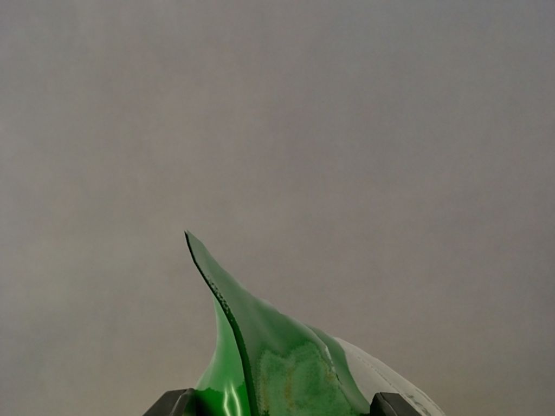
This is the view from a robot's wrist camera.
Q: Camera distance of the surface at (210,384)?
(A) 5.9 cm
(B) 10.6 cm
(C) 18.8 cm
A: (B)
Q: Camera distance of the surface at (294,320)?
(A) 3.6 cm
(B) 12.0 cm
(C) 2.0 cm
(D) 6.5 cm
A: (B)
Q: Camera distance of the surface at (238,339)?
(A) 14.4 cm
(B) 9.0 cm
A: (B)
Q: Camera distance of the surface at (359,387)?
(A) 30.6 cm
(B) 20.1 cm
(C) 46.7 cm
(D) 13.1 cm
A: (D)
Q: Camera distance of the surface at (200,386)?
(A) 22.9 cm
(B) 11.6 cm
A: (B)
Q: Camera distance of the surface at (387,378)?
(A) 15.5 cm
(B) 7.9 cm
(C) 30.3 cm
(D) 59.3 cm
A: (A)
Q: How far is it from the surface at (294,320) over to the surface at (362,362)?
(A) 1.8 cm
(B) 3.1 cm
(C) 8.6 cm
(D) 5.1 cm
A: (B)
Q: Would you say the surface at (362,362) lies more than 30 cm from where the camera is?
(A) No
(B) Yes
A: (A)
